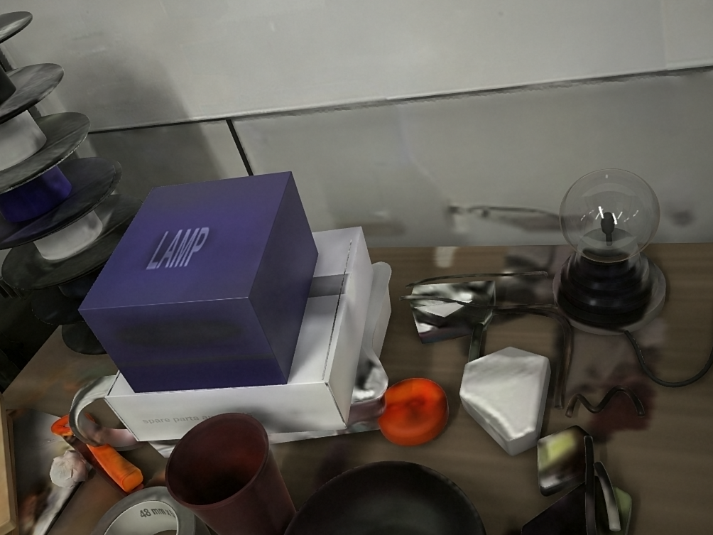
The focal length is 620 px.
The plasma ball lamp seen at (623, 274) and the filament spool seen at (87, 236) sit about 655 millimeters from each other.
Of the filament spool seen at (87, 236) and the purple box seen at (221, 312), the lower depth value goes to the purple box.
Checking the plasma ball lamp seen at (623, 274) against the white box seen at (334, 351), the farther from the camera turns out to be the plasma ball lamp.
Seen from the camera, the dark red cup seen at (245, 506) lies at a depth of 491 millimeters.
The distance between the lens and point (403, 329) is 752 millimeters.
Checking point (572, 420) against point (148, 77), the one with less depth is point (572, 420).
